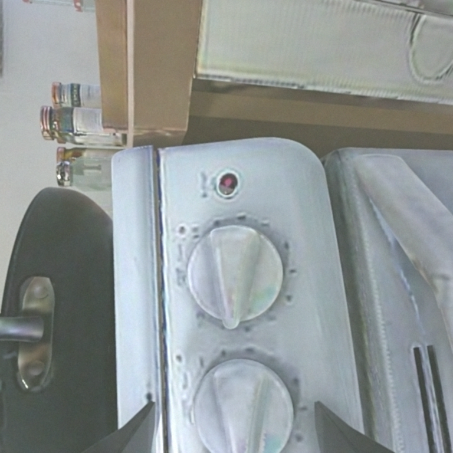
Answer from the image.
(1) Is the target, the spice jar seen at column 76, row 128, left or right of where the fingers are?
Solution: left
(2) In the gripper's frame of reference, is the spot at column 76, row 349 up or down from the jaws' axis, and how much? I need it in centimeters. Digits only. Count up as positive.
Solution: +1.7
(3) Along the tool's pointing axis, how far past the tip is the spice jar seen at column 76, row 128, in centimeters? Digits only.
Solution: 27.6
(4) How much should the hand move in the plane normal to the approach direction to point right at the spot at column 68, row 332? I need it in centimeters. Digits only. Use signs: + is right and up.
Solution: (-10.3, +2.8)
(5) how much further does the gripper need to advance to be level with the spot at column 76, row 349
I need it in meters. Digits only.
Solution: 0.056
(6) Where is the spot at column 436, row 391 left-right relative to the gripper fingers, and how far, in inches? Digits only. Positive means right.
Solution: +4.5
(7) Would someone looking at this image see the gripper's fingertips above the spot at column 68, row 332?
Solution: nope
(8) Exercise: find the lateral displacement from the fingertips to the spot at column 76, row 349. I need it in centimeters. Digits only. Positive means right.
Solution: -9.9
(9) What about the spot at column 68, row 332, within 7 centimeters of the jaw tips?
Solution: nope
